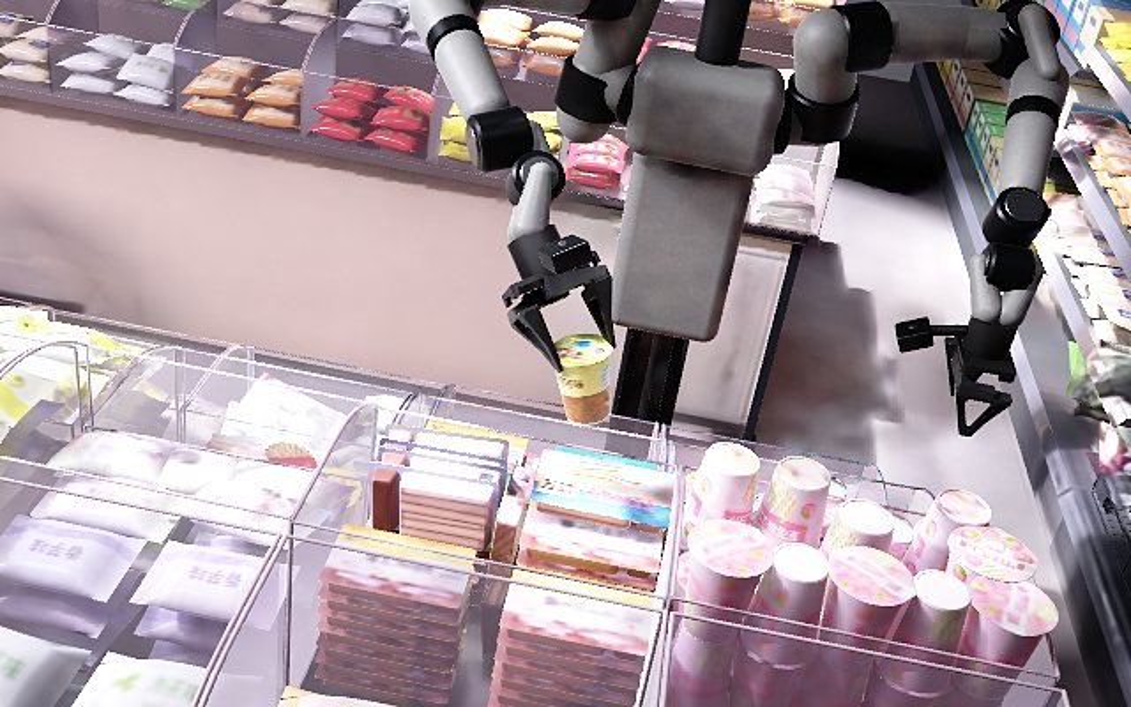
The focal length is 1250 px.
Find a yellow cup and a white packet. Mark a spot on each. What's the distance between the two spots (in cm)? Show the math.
Yellow cup: at (580, 368), depth: about 131.1 cm
White packet: at (83, 453), depth: about 118.9 cm
Offset in the image plane: about 48.1 cm
Depth offset = 131.1 - 118.9 = 12.2 cm
Distance = sqrt(offset in the image plane^2 + depth offset^2) = sqrt(48.1^2 + 12.2^2) = 49.6 cm
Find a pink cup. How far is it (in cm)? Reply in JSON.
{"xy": [988, 557], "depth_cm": 98.5}
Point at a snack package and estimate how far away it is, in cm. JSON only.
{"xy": [621, 495], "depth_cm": 108.5}
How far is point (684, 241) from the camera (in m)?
1.76
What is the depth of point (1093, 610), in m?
2.71
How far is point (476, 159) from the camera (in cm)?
133.4
